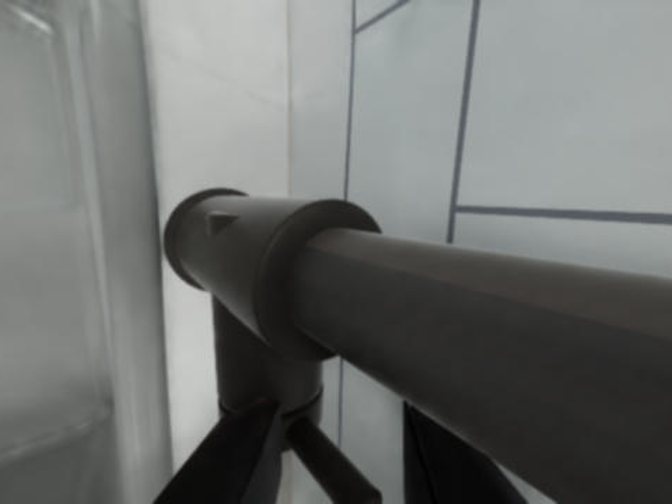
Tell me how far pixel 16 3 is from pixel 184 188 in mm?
98

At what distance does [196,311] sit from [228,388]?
43mm

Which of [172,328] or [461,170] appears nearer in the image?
[461,170]

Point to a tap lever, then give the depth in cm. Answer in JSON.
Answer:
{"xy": [335, 472], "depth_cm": 5.9}

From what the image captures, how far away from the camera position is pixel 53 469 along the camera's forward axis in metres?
0.128

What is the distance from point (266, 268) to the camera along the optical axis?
0.152 ft

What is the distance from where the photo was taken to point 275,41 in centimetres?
10.7

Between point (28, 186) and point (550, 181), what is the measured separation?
0.573 feet

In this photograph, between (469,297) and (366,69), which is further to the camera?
(366,69)

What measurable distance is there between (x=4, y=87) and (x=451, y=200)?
16.4cm

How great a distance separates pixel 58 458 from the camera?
0.132 meters

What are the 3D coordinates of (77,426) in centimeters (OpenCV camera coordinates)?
(-12.0, 8.2, 14.2)

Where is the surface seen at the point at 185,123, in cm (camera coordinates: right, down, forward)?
(-4.7, -4.0, 9.4)

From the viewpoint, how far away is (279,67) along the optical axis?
0.359ft

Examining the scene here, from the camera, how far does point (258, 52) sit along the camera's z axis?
10.4 cm

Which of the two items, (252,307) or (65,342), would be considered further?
(65,342)

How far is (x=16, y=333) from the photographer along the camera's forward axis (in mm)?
126

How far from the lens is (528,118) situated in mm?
50
